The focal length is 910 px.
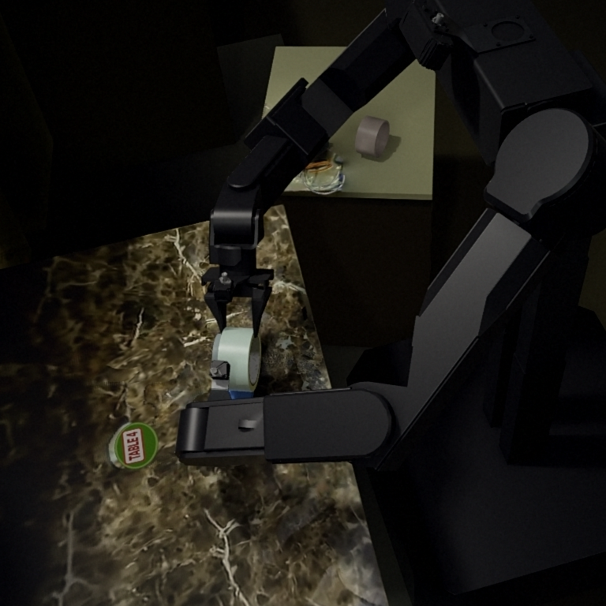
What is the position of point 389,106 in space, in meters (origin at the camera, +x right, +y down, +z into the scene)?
(0.201, -0.457, 2.108)

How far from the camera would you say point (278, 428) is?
109.4 cm

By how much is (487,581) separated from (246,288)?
823 millimetres

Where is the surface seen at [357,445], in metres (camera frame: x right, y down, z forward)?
(0.063, 0.164, 1.044)

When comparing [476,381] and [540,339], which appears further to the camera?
[476,381]

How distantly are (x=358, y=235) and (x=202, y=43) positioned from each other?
0.926 metres

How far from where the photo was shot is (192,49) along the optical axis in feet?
8.659

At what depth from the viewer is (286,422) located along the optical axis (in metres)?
1.090

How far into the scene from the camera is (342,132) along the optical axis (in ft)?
6.781

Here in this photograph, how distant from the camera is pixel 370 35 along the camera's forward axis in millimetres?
1359

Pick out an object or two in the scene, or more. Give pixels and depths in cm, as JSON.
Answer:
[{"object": "tape roll", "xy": [375, 146], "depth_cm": 195.6}]

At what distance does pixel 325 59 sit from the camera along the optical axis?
2235 mm

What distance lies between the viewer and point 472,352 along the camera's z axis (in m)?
1.037

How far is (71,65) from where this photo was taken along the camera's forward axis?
8.516ft

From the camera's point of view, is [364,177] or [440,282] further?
[364,177]

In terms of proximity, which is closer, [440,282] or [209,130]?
[440,282]

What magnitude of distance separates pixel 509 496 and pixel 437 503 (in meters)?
0.148

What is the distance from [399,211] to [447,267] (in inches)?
36.58
